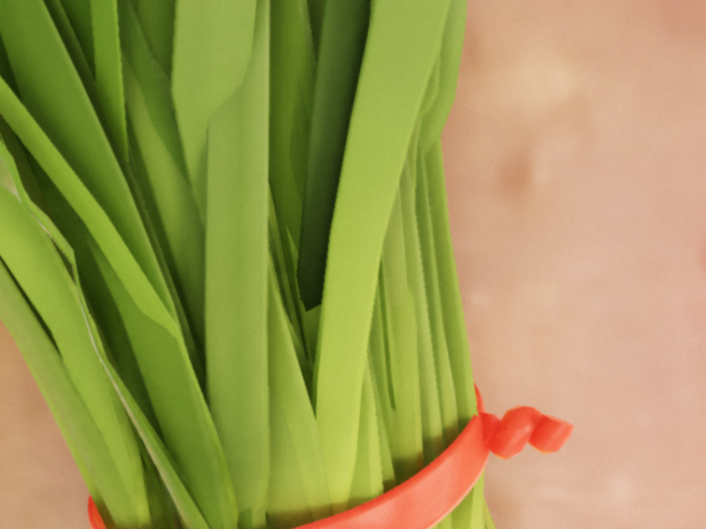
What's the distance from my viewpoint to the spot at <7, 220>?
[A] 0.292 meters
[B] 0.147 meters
B
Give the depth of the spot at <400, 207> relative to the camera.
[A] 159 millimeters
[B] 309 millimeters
A
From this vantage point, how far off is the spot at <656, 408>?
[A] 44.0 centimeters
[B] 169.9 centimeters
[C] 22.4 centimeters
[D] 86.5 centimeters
C
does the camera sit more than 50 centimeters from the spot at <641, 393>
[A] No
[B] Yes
A
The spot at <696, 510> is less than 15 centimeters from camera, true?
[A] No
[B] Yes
A
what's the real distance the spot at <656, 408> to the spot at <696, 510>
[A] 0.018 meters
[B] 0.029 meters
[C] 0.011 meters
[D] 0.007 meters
B
